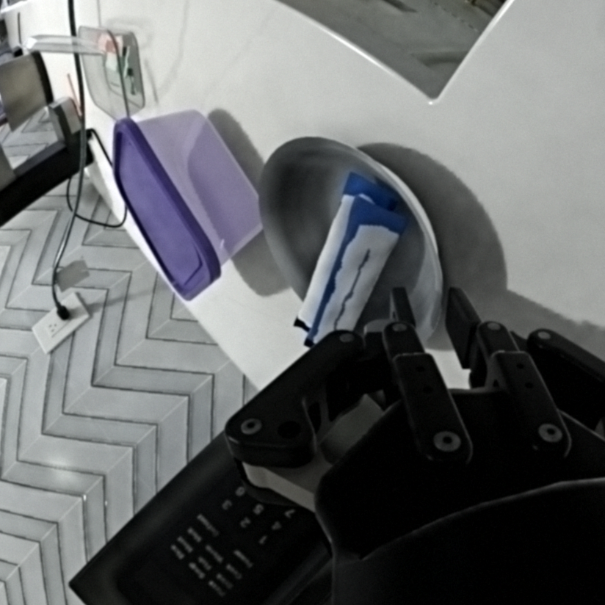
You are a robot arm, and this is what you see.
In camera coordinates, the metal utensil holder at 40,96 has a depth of 0.692 metres.
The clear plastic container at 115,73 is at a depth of 0.301 metres.
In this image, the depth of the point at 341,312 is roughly 0.221 metres.
